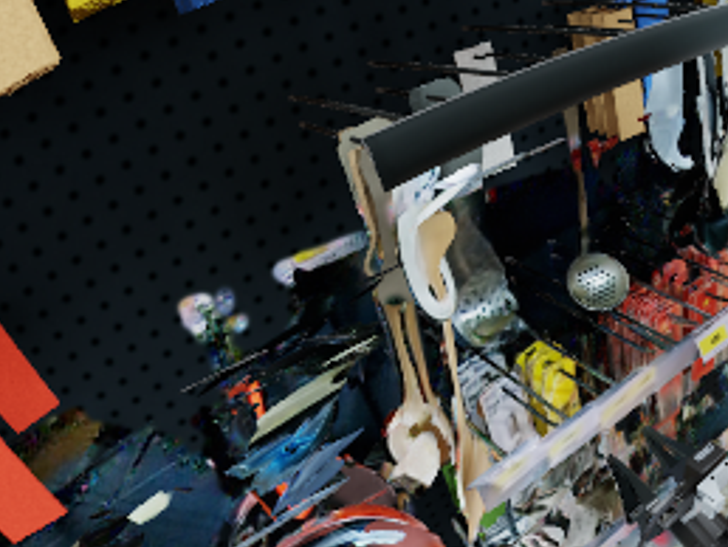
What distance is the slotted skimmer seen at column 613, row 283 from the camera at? 0.74 m.
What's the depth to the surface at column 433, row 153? 0.41 m.
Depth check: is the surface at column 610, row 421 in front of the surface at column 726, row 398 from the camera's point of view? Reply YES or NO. YES.
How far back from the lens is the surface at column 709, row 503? 0.52 m.
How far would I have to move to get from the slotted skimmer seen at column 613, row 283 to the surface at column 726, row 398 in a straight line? 0.88 m.
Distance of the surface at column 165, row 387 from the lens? 0.73 m.
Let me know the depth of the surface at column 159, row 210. 0.65 m.
